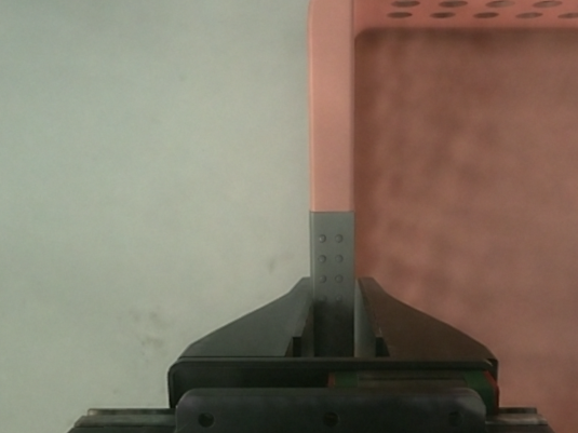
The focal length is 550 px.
Find the distance between point [355, 367] and the camera. No need to be exact.
Approximately 10 centimeters.
Now determine: point [210, 406] or point [328, 44], which is farther from the camera?
I think point [328, 44].
Check: point [382, 427] nearer than 4 centimeters to camera?
no
What's the camera depth reading for point [192, 400]? No need to be exact.
Roughly 9 centimeters from the viewpoint.
Need depth of point [32, 260] from the camera. No need to be exact.
Point [32, 260] sits about 25 centimeters away.
What's the z-distance of point [548, 44] from the camera? No need to be exact.
Point [548, 44] sits about 21 centimeters away.
Measure how far point [210, 406] and point [548, 44] are from each other. No need to be exact.
It's about 19 centimeters.
